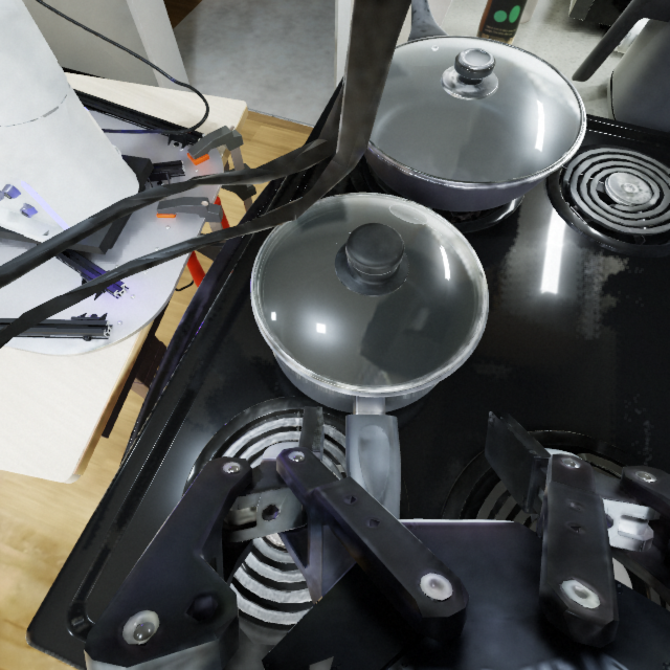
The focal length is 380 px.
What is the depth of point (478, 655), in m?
0.06
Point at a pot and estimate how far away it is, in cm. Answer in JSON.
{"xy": [377, 439], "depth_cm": 26.1}
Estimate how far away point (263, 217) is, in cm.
10.5
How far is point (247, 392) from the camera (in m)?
0.36
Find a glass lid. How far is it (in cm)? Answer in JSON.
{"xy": [358, 265], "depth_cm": 26.6}
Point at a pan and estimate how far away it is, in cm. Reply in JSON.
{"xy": [477, 201], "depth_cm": 40.4}
